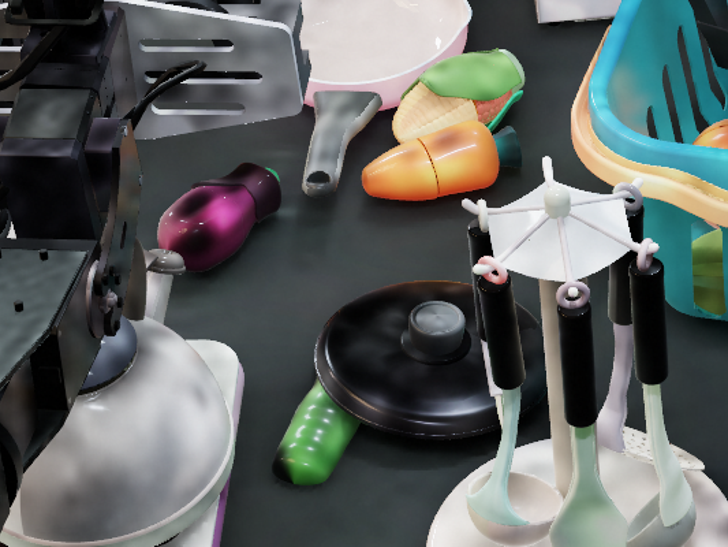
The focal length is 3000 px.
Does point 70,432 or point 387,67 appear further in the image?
point 387,67

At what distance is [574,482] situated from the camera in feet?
4.046

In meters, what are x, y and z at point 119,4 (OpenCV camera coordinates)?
(-0.088, -0.096, 1.076)

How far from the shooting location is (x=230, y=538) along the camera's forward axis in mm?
1355

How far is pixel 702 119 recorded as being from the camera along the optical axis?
1544 mm

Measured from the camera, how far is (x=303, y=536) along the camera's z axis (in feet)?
4.431

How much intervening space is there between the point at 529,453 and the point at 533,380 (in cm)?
4.5

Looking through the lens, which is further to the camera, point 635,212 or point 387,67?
point 387,67

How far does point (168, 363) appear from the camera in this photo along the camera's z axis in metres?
1.307

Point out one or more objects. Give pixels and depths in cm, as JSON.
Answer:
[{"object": "purple eggplant", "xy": [256, 196], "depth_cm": 149.8}, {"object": "orange carrot", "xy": [407, 166], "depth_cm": 149.7}, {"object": "green vegetable", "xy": [313, 442], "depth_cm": 137.8}, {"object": "toy ladle", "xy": [526, 503], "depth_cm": 129.4}]

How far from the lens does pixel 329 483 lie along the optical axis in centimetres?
137.4

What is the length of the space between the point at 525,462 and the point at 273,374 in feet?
0.471

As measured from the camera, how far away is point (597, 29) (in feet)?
5.282

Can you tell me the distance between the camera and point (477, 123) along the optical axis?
4.938ft

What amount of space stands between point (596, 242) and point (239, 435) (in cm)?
28.0

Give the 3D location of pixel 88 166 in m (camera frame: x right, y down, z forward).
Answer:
(-0.095, -0.037, 1.033)

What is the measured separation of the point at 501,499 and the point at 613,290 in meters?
0.100

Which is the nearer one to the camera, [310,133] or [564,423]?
[564,423]
